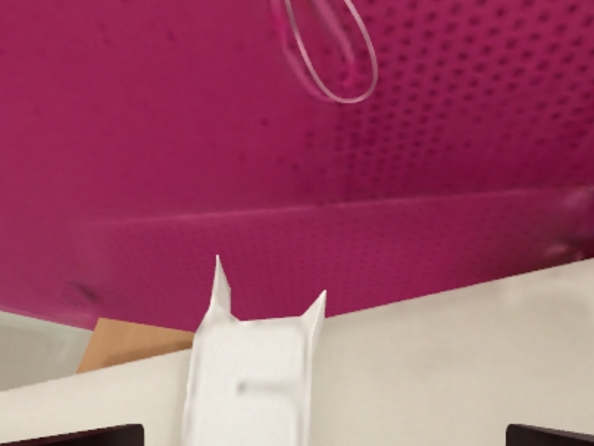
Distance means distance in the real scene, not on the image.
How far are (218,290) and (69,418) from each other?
0.198ft

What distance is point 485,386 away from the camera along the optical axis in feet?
0.503

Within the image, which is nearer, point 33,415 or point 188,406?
point 188,406

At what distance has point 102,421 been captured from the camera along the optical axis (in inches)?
6.02

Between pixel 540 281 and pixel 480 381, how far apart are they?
44 mm

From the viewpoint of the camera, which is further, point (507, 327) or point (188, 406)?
point (507, 327)

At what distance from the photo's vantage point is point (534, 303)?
16.7 centimetres

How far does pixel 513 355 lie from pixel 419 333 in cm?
3.1

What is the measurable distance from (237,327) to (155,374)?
39 millimetres

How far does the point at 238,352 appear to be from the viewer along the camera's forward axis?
0.137 m

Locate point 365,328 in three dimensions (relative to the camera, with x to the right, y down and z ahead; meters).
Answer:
(0.023, 0.036, 0.165)

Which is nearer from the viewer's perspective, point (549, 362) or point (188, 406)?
point (188, 406)

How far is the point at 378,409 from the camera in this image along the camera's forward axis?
0.496 ft

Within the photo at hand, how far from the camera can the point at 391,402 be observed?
0.152 m

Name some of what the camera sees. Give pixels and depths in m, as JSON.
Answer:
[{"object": "white block", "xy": [227, 417], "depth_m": 0.129}]

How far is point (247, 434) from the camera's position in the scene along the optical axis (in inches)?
4.97

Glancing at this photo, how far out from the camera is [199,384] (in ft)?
0.436

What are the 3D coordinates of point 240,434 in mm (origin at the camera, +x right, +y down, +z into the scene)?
(-14, 54, 126)
